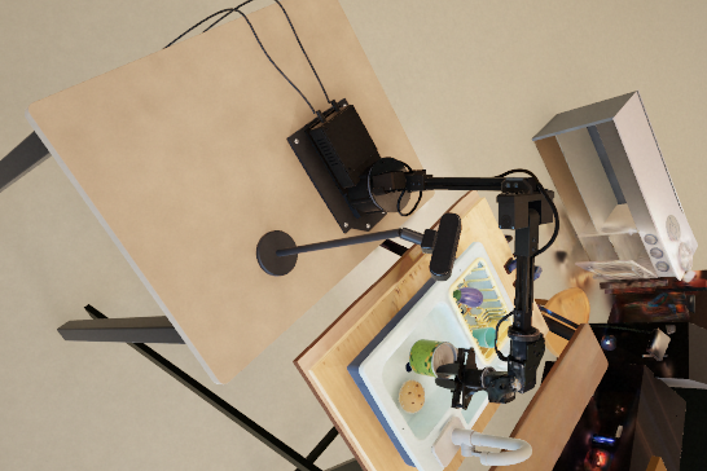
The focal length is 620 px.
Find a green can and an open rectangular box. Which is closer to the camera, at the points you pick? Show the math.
Green can: pixel (421, 357), depth ≈ 106.4 cm
Open rectangular box: pixel (613, 130), depth ≈ 265.1 cm
Depths: 106.4 < 265.1
Closer: green can
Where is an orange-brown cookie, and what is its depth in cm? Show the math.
Pixel: (409, 395)
Edge pixels: (411, 379), (411, 412)
Span in the image = 412 - 379 = 33 px
Real span ≈ 5.8 cm
Distance from the camera = focal length · real span / span in the image = 620 · 5.8 / 33 = 109.0 cm
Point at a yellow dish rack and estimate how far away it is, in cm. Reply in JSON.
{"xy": [487, 357], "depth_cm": 119.9}
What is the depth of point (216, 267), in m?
0.942
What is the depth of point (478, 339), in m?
1.187
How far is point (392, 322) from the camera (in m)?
1.118
